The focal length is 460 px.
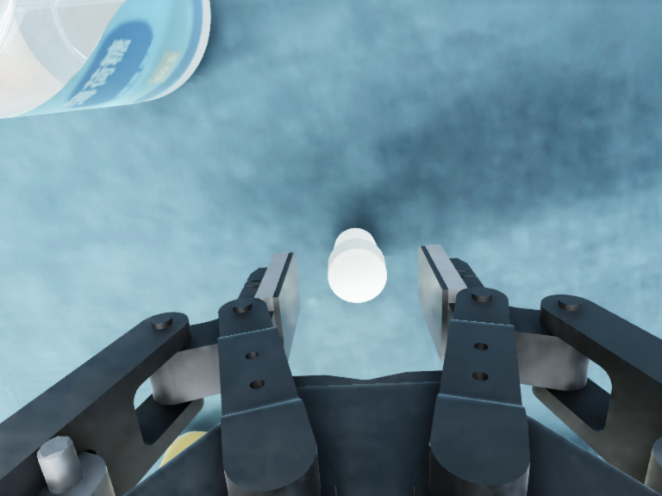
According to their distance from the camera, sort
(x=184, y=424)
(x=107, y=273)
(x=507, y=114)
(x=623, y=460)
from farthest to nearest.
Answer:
(x=107, y=273) > (x=507, y=114) > (x=184, y=424) > (x=623, y=460)

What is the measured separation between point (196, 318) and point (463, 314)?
0.130m

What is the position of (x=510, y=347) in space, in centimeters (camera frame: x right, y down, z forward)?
(3.2, 1.8, 8.1)

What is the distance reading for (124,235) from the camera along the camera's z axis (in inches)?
7.31

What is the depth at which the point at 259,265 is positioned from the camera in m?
0.189

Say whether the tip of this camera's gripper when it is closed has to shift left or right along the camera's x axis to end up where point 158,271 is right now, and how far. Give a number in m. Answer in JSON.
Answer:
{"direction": "left", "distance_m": 0.081}

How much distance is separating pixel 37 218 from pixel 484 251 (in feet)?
0.593

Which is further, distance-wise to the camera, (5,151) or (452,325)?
(5,151)

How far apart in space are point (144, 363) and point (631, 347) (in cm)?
9.7

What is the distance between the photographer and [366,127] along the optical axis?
0.553 feet

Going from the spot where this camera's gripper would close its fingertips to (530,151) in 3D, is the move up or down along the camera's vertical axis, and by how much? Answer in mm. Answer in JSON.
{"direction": "up", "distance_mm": 47}

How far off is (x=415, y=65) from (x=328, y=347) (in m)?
0.120

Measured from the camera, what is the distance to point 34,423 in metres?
0.078

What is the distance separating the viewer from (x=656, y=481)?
72 mm

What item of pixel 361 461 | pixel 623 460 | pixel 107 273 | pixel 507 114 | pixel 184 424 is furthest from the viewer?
pixel 107 273

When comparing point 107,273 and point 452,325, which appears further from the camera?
point 107,273

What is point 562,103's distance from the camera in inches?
6.46

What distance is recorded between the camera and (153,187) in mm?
178

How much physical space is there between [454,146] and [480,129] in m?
0.011

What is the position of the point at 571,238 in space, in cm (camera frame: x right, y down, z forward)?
(9.6, -0.4, 18.2)

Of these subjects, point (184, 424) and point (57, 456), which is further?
point (184, 424)

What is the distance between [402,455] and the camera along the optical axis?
0.222 ft

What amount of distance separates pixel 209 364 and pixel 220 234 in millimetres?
84

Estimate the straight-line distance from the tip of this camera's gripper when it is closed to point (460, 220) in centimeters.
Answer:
5.5

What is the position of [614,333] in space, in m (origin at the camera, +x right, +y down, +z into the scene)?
(0.057, 0.017, 0.092)

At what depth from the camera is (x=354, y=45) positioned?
0.522ft

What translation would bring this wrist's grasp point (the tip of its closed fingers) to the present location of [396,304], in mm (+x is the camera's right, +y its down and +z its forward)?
(19, 13, 41)
